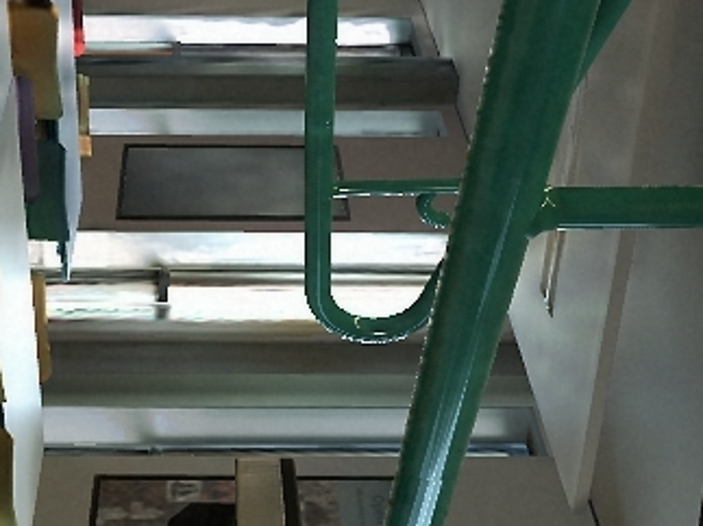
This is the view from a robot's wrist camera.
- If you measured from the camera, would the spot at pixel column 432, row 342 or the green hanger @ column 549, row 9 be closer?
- The green hanger @ column 549, row 9.
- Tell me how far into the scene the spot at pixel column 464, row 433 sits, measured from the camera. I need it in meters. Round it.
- 0.19 meters.
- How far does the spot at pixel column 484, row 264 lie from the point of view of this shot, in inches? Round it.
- 6 inches.
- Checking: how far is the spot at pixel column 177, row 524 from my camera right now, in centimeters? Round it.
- 15 centimeters.
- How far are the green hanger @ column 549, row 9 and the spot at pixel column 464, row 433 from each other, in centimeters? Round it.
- 8 centimeters.
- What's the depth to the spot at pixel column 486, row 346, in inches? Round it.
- 7 inches.
